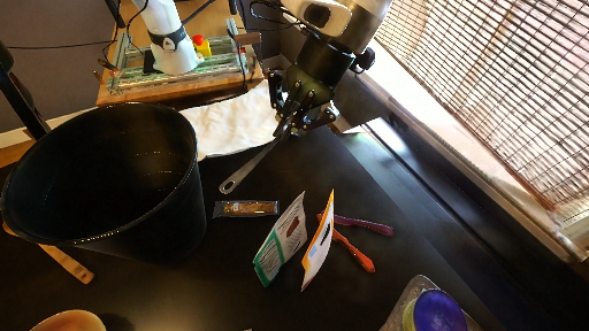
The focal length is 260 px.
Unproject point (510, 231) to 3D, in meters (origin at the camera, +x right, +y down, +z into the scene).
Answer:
(0.848, 0.260, 1.035)

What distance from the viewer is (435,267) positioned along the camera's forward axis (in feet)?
1.898

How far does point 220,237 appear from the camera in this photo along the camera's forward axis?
2.029 ft

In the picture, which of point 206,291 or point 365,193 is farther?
point 365,193

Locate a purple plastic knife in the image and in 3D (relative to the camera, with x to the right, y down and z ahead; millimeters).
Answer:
[339, 218], at (111, 131, 644)

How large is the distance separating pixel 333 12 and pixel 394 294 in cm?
53.1

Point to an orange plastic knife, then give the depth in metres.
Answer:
[335, 236], 0.617 metres

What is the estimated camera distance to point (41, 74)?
5.283 feet

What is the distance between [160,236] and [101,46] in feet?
5.911

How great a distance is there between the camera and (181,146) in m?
0.534

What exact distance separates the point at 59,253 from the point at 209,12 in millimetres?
1279

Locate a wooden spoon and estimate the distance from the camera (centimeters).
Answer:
(68,266), 56.9 centimeters

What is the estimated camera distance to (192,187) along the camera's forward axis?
443 mm

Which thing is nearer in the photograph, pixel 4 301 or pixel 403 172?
pixel 4 301

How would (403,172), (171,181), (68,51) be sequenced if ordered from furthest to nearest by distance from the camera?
(68,51) → (403,172) → (171,181)

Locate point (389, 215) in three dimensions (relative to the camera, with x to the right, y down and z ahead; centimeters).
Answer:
(23.6, 12.4, 65.5)

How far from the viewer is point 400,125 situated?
1.348 meters

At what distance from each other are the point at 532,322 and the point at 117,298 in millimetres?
1112

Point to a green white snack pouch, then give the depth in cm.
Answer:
(278, 247), 49.9 cm

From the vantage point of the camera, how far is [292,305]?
53.2 cm

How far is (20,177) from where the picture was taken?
40.2 centimetres

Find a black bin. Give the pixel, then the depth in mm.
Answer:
[98, 156], 517 mm
